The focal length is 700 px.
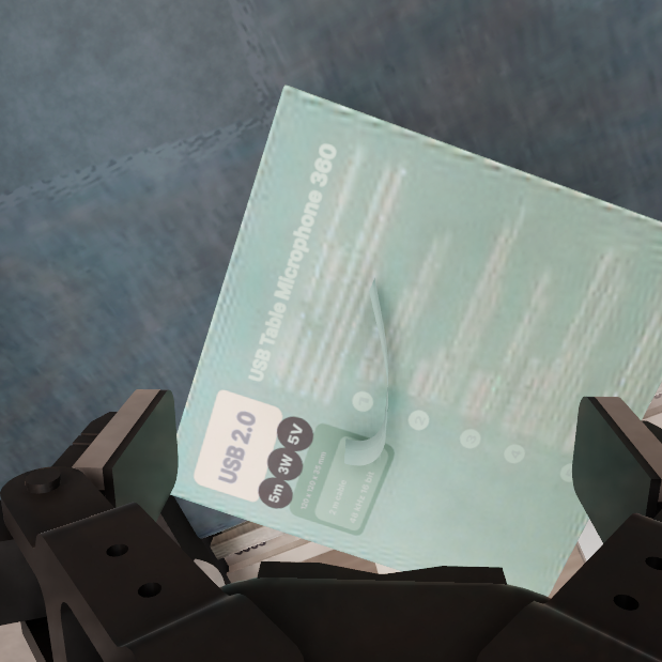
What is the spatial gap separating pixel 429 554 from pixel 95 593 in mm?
223

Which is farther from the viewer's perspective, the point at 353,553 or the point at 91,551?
the point at 353,553

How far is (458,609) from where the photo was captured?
0.081 metres

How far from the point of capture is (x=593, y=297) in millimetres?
245

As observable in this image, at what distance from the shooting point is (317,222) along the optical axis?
0.799 feet

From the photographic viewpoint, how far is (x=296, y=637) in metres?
0.076

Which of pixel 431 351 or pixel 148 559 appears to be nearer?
pixel 148 559

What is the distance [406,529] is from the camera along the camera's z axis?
276mm

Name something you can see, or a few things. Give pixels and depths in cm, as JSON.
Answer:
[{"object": "curled strip", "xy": [356, 450], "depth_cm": 25.8}]

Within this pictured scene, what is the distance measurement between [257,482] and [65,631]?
19.0 cm

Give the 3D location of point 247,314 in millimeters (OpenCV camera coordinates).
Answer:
(-30, -6, 255)

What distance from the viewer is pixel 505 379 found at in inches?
10.07

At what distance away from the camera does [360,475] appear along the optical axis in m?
0.270

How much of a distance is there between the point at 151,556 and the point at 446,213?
183 millimetres

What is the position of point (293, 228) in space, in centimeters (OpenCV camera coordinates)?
(-1.3, -3.6, 24.5)

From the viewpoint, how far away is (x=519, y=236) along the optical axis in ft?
0.790

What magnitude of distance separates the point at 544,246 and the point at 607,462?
127mm
